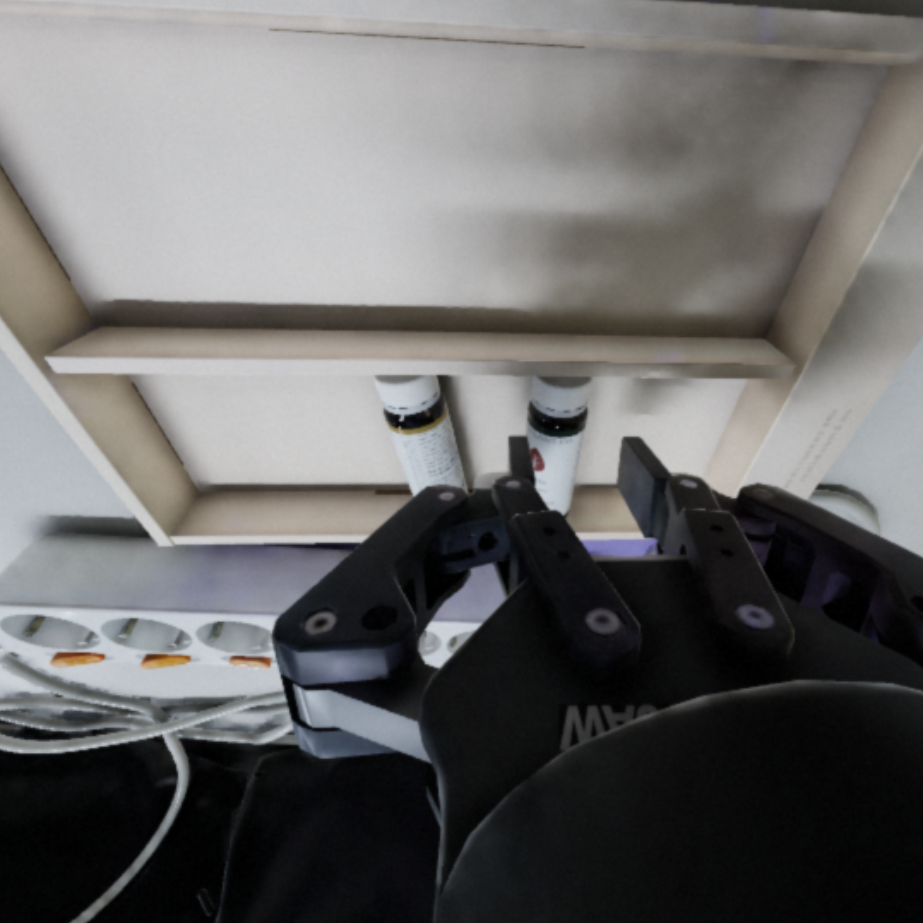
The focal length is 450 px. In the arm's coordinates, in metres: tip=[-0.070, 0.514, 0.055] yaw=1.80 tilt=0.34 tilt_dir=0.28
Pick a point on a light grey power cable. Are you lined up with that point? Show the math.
Light grey power cable: pixel (95, 701)
Going straight down, the gripper lands at: (570, 452)
Offset right in the picture ≈ -0.344 m
Offset up in the picture ≈ -0.281 m
Picture right, in the arm's axes = (cos(yaw), sin(yaw)) = (cos(1.80), sin(1.80)) = (-0.227, 0.974)
Picture up, in the arm's axes = (-sin(yaw), cos(yaw)) = (-0.974, -0.227)
Move = offset right · picture right + offset up · picture up = -0.344 · (-0.227, 0.974) + (-0.281) · (-0.974, -0.227) = (0.352, -0.271) m
New position = tip + move = (-0.070, 0.514) + (0.352, -0.271) = (0.282, 0.243) m
Distance to move = √(0.352² + (-0.271)²) = 0.444 m
Lined up (within 0.02 m)? 0.444 ≥ 0.02, so no
